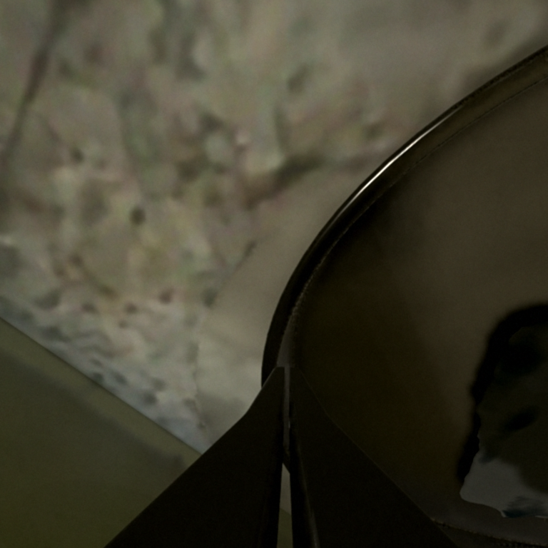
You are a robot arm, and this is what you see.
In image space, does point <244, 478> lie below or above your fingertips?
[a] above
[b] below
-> [b] below
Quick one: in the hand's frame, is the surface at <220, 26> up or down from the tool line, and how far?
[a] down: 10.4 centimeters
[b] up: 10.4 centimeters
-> [b] up: 10.4 centimeters
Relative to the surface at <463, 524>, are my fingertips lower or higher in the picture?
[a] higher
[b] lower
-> [a] higher
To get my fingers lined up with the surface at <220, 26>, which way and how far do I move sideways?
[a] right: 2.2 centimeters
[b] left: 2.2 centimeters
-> [b] left: 2.2 centimeters
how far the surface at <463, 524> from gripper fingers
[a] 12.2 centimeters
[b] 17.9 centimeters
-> [b] 17.9 centimeters
